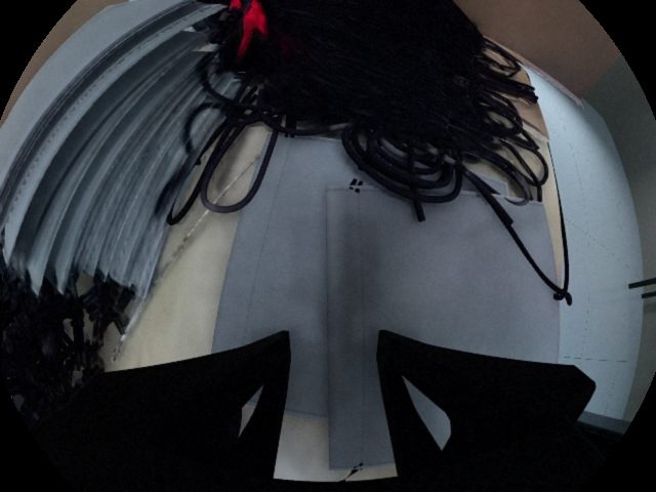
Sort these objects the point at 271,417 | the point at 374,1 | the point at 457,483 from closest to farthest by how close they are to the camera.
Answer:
the point at 457,483, the point at 271,417, the point at 374,1

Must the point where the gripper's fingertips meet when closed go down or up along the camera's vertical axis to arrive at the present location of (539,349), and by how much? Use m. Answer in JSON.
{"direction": "down", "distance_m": 0.028}

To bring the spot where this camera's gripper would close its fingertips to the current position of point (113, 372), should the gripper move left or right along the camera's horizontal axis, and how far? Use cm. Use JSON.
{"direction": "left", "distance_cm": 3.7}

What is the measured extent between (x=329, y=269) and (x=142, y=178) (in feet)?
0.382

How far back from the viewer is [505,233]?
0.124 meters

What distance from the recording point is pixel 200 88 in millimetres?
124

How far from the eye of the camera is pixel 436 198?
120 mm

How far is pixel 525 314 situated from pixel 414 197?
0.340 feet

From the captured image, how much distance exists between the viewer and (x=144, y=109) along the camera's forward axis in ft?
0.295

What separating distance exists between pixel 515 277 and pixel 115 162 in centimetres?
23.1

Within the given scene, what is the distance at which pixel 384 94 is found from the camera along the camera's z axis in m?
0.118

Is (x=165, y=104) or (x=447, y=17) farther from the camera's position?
(x=447, y=17)

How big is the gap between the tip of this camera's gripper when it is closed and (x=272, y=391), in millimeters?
32

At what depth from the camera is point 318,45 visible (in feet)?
0.369

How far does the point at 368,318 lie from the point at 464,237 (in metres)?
0.071

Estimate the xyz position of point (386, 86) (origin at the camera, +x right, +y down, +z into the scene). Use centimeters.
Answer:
(3.4, -9.1, 11.5)

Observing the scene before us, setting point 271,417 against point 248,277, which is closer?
point 271,417

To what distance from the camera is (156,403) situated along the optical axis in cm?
2.1

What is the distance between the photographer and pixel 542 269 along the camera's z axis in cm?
12.0

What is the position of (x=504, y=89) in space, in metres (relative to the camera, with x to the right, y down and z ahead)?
(0.159, -0.140, 0.144)

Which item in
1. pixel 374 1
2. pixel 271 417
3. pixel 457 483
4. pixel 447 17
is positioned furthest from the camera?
pixel 447 17

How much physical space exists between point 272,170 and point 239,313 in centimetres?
8.1

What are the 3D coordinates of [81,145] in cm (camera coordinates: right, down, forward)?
(-11.3, -4.6, 6.2)

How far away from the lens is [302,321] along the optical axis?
0.114m

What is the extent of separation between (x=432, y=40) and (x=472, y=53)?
6.0 centimetres

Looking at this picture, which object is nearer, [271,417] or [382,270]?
[271,417]

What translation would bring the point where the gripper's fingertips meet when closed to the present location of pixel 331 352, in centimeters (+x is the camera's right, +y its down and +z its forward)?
(-0.1, 1.0, 1.5)
